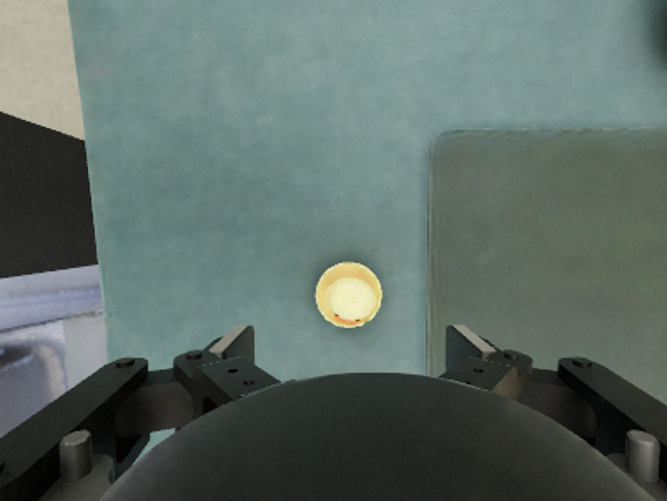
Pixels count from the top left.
**For the log: distance between pixel (x=360, y=233) and pixel (x=285, y=332), in millimetres? Leave out the unit.**
94

**which one closer to camera, pixel (x=360, y=233) or pixel (x=142, y=373)?**
pixel (x=142, y=373)

**Say how far pixel (x=223, y=401) is from pixel (x=142, y=373). Use millimetres. Leave out the unit.**
41

**Work out how far pixel (x=185, y=0) is from the camera's viewpoint. Use millimetres. Leave out the unit.**
258

**Pixel (x=223, y=401) or pixel (x=285, y=332): which one is nearer the camera?**
pixel (x=223, y=401)

**depth from camera for pixel (x=664, y=350)
Use millimetres. Leave out the unit.**
260

